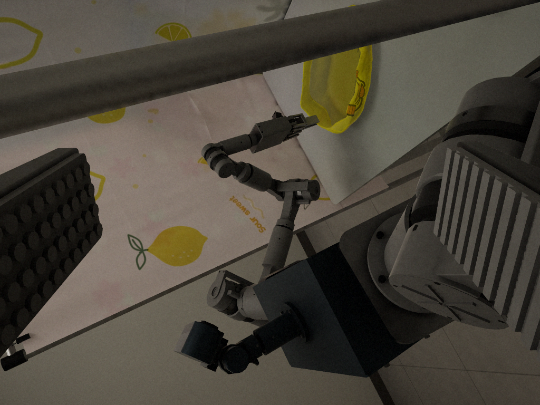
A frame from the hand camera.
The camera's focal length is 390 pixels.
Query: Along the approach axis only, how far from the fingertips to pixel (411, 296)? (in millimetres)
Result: It's 128 millimetres.
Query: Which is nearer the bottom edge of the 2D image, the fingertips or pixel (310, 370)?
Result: Pixel (310, 370) is closer to the bottom edge than the fingertips.
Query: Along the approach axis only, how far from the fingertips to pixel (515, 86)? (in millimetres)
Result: Looks like 182 millimetres.
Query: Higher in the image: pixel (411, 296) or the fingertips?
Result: In the image, the fingertips appear higher than pixel (411, 296).
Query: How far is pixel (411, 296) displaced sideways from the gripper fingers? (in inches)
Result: Just about 3.9 inches right.
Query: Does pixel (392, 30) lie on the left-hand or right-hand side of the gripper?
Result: Right for pixel (392, 30).
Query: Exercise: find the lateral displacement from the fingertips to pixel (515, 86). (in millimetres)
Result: My estimate is 169 millimetres right.
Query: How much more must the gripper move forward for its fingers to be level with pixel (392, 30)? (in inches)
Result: Pixel (392, 30): 6.8 inches.
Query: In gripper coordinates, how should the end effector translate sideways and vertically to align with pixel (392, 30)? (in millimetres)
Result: It's 78 millimetres right and 37 millimetres up.
